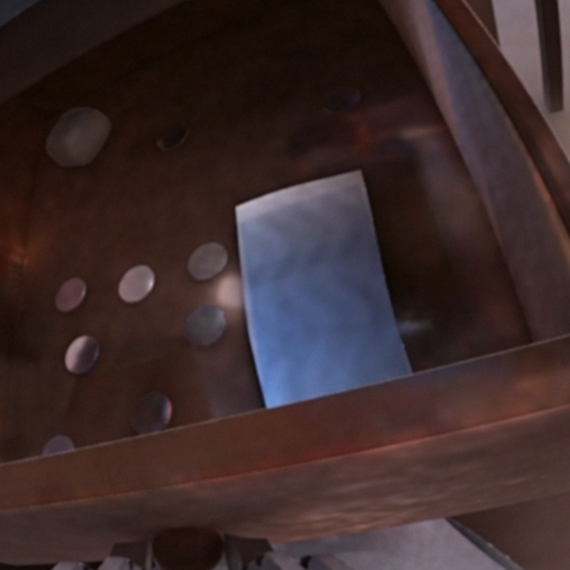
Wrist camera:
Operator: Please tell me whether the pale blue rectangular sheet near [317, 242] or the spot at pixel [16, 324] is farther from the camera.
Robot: The spot at pixel [16, 324]
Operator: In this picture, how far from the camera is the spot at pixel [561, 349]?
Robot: 13.1 centimetres
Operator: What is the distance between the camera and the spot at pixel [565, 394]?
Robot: 12.5 centimetres
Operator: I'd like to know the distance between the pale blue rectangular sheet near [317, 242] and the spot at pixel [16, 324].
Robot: 22.1 centimetres
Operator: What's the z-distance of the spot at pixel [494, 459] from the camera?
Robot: 15.8 centimetres
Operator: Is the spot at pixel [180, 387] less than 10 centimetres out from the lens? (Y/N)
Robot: N
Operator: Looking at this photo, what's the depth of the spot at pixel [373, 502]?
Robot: 19.2 centimetres
